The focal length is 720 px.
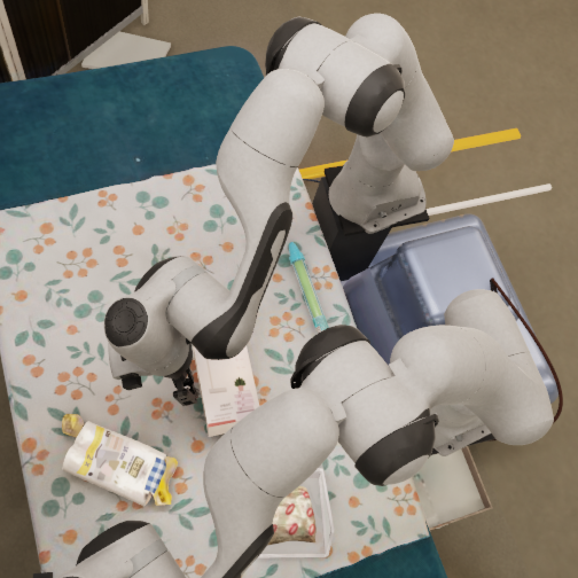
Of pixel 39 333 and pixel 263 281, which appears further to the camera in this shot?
pixel 39 333

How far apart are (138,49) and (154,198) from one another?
123.5 centimetres

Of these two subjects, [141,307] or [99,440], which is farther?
[99,440]

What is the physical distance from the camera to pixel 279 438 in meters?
0.856

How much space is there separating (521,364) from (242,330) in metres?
0.432

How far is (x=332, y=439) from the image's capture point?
871 mm

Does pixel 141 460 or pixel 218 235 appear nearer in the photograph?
pixel 141 460

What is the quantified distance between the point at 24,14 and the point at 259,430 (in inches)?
68.38

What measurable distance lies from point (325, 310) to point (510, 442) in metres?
0.524

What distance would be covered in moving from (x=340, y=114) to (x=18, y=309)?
80.5 centimetres

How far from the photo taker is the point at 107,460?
4.299 feet

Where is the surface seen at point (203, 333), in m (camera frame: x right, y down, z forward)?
(-0.123, 0.063, 1.032)

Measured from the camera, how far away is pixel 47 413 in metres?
1.373

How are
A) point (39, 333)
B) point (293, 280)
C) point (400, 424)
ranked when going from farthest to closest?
point (293, 280) > point (39, 333) > point (400, 424)

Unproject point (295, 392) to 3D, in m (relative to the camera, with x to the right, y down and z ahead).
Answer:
(0.008, 0.127, 0.885)

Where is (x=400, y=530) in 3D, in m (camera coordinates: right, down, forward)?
(0.212, 0.458, 1.386)

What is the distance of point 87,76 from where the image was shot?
1.671m

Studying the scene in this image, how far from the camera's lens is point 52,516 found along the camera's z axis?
1.308m

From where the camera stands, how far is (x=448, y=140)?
1.279 metres

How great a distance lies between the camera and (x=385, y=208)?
157.9cm

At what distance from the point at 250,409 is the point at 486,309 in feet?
1.551

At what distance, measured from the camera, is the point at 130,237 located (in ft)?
5.026

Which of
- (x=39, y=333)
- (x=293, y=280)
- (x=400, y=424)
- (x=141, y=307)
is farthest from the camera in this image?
(x=293, y=280)
